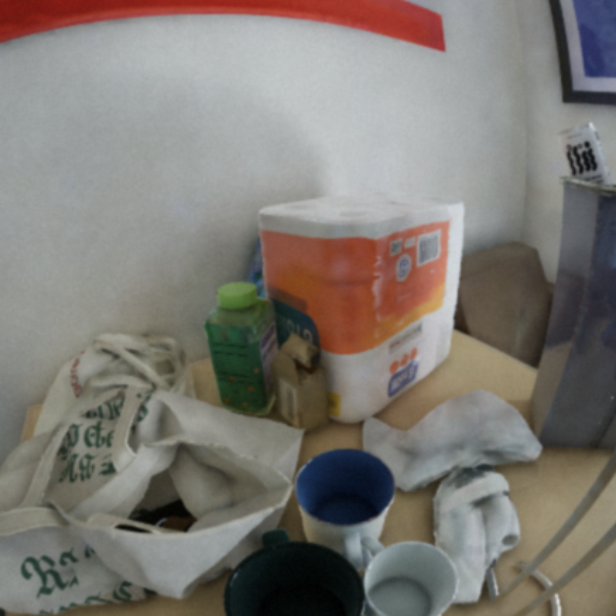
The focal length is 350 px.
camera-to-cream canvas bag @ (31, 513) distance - 19 cm
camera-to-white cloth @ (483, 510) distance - 29 cm
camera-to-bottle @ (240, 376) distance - 49 cm
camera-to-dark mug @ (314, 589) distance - 26 cm
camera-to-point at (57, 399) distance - 46 cm
